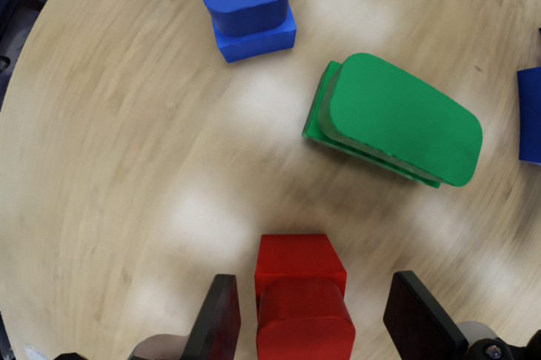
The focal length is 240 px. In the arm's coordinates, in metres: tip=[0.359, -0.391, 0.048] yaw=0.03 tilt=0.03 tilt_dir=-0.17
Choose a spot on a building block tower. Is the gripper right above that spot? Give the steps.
Building block tower: pixel (536, 141)
Going straight down, the gripper lands at: (304, 253)
Gap right in the picture ≈ 0.148 m
Gap up in the picture ≈ 0.068 m
Picture right, in the arm's axes = (cos(yaw), sin(yaw)) = (cos(0.03), sin(0.03)) = (1.000, 0.030)
Picture up, in the arm's axes = (-sin(yaw), cos(yaw)) = (-0.030, 1.000)
Move = gap right * picture right + gap up * picture up = 0.148 * (1.000, 0.030) + 0.068 * (-0.030, 1.000) = (0.146, 0.072) m
Target = tip + move = (0.359, -0.391) + (0.146, 0.072) = (0.505, -0.319) m
Distance to move = sqrt(0.146^2 + 0.072^2) = 0.163 m
Lined up (within 0.02 m)? 0.163 >= 0.02, so no
